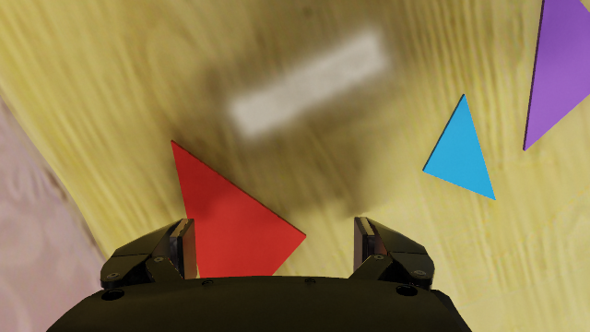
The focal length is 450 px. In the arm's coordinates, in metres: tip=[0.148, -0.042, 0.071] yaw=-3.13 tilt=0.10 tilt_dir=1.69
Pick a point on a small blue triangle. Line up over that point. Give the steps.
Small blue triangle: at (457, 142)
Spot straight below the gripper: (277, 206)
Offset right in the picture ≈ 0.089 m
Offset up in the picture ≈ 0.035 m
Picture right, in the arm's axes = (cos(yaw), sin(yaw)) = (cos(-3.13), sin(-3.13)) = (-1.000, -0.012)
Picture up, in the arm's axes = (-sin(yaw), cos(yaw)) = (0.012, -1.000)
Move = offset right × picture right + offset up × picture up = 0.089 × (-1.000, -0.012) + 0.035 × (0.012, -1.000) = (-0.089, -0.036) m
New position = tip + move = (0.148, -0.042) + (-0.089, -0.036) = (0.059, -0.078) m
Distance to move = √((-0.089)² + (-0.036)²) = 0.096 m
Lined up to begin with (within 0.02 m)? 0.096 ≥ 0.02, so no
